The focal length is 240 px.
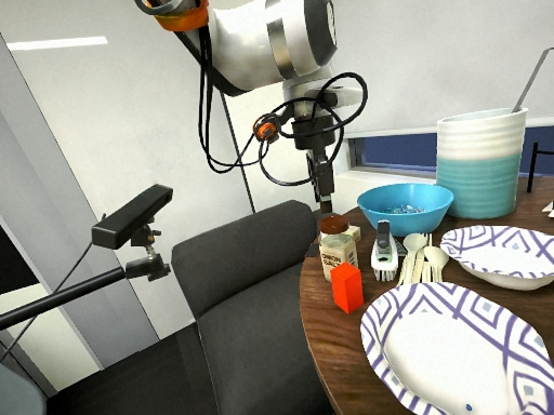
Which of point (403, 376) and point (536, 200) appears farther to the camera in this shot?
point (536, 200)

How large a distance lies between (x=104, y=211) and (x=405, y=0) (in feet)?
6.11

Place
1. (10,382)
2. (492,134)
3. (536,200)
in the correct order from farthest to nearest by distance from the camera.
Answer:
(10,382) → (536,200) → (492,134)

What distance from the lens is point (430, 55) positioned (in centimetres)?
100.8

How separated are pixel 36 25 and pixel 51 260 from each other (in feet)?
3.94

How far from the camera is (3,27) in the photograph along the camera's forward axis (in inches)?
42.76

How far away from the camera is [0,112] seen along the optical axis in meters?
1.14

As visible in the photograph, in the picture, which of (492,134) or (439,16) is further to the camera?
(439,16)

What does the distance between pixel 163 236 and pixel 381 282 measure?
153.1 centimetres

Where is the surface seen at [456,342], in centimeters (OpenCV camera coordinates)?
(19.2, 14.4, 25.4)

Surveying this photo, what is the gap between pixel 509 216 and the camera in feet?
1.51

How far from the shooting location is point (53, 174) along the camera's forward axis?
126.5 cm

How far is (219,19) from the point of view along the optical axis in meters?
0.29

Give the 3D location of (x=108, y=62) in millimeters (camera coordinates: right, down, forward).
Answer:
(-904, -782, 1275)

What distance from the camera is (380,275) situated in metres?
0.39

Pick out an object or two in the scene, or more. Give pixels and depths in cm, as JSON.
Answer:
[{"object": "blue bowl", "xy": [425, 192], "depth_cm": 52.8}, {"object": "spoon", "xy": [414, 239], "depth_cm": 44.3}, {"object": "white patterned bowl", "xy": [531, 263], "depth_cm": 34.2}, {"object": "scrub brush", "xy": [381, 262], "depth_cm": 37.4}]

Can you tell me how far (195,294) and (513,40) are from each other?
1.72 metres

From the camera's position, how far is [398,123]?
1.24 meters
